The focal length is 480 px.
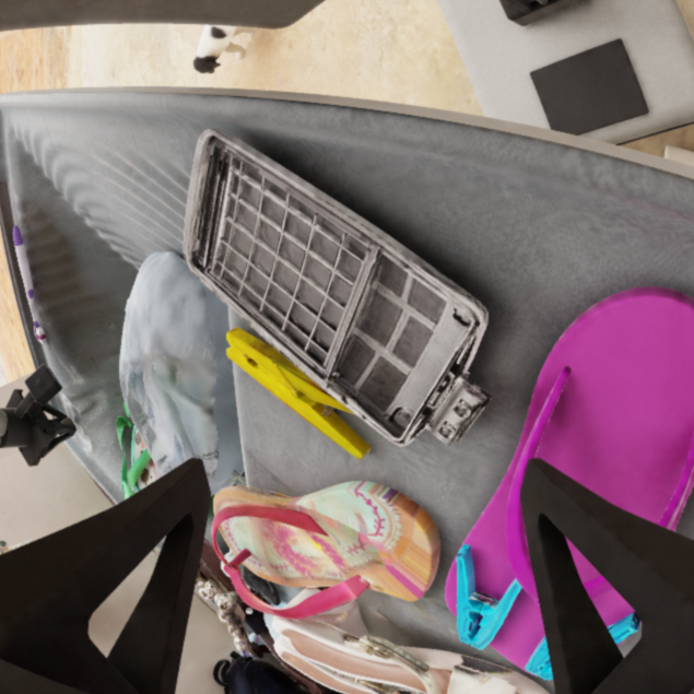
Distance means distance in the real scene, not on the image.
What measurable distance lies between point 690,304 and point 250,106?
169mm

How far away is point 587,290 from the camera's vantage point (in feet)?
0.460

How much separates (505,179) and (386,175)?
4.9 centimetres

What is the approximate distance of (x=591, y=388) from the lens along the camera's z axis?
14.3cm

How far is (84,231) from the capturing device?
1.836ft

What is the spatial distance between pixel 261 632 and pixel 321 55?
56.63 inches

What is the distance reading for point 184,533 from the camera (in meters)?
0.107

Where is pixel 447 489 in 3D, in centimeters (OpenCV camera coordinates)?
(4.7, 6.8, 21.9)

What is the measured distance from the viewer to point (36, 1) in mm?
135

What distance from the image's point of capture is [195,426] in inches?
17.20

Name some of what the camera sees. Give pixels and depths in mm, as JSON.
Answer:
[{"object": "blue clothes peg", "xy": [490, 621], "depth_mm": 217}, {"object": "grey plastic grid", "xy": [408, 325], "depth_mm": 187}, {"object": "pink strapped flip flop", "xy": [349, 536], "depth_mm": 273}]

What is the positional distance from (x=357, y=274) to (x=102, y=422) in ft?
2.098

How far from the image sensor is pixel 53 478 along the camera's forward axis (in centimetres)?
67.3

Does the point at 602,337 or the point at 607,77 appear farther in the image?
the point at 607,77

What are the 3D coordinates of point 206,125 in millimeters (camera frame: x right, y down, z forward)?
(-70, -106, 209)

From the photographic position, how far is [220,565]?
1.565 ft

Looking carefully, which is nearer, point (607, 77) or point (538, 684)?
point (538, 684)

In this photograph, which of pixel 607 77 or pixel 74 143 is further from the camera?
pixel 607 77
